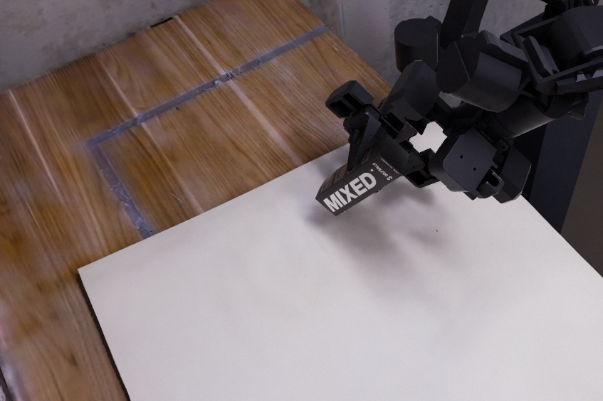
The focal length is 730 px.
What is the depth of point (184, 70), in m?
1.323
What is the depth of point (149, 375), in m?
0.937
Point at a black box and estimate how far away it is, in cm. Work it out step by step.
Location: (342, 184)
Edges: (355, 165), (374, 193)
Span in the image = √((374 - 355)² + (193 - 165)²) = 34 px
True span ≈ 4.5 cm
Distance from the camera = focal length × true span / span in the image = 730 × 4.5 / 34 = 96.6 cm
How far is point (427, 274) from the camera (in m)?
0.979
